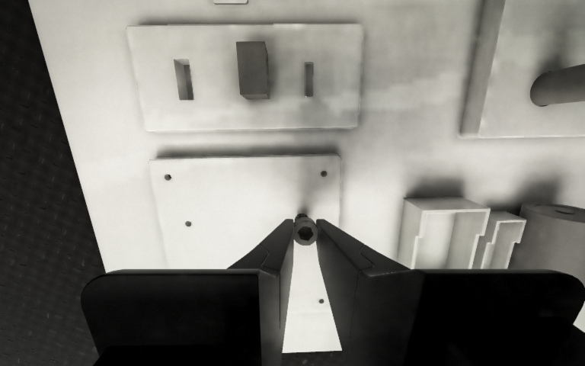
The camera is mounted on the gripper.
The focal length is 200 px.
Input: Judging by the image, how wide do you think the grey block is in cm? Digits only.
Output: 1.4
Input: Using depth, how far is the small grey bolt seen at (306, 223) from the grey block seen at (258, 71) in cm? Digits only.
Output: 7.3
Input: What is the depth value of the small grey bolt in cm? Digits only.
Output: 10.0
Input: Camera-to-grey peg range in cm? Digits only.
Output: 9.5
